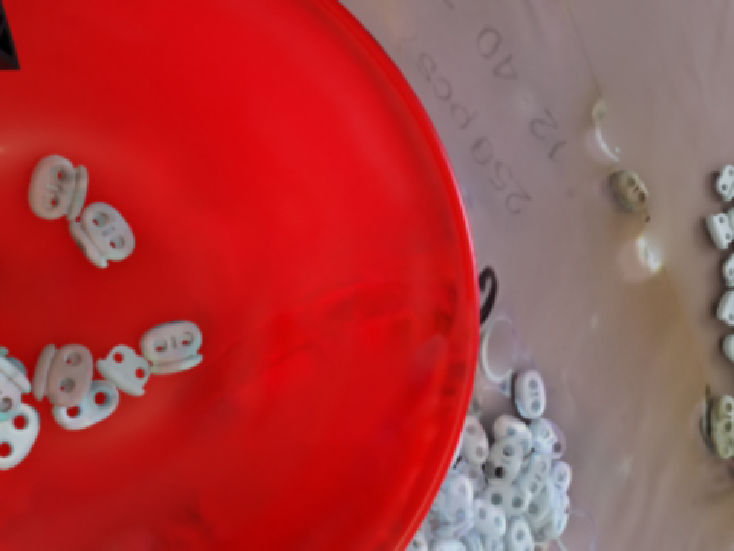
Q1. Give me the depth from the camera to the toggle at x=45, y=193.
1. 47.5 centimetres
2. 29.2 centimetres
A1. 2

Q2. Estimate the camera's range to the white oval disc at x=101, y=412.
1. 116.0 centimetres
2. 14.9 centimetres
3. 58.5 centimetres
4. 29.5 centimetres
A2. 4

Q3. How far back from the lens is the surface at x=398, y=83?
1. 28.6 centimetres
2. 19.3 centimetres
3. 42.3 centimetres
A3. 1

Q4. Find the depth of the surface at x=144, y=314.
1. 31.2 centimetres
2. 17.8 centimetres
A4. 1

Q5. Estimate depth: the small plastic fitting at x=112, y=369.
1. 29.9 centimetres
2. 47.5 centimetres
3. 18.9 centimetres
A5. 1

